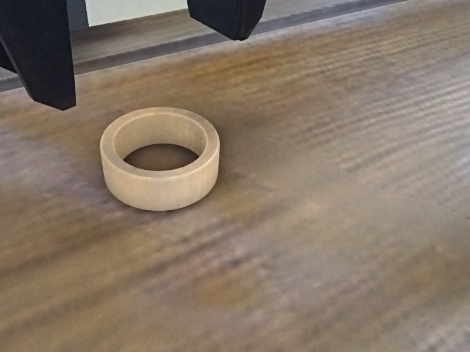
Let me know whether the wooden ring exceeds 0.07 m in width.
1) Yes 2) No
2)
